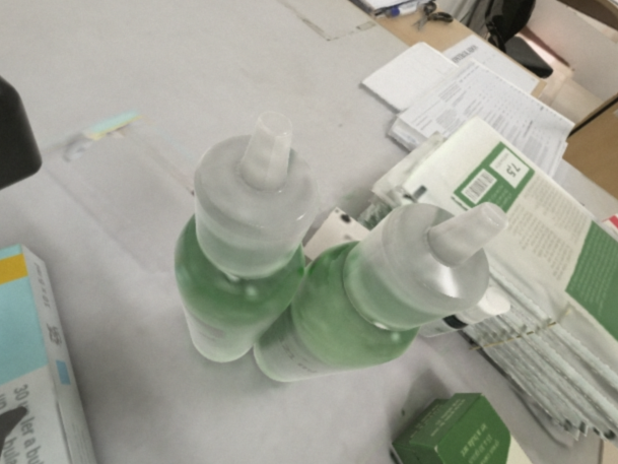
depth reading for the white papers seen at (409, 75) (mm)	452
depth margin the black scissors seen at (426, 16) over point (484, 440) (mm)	561
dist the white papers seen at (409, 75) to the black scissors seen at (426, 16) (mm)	438
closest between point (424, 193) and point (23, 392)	point (23, 392)
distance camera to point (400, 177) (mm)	218
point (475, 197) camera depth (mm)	217
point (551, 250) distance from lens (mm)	214
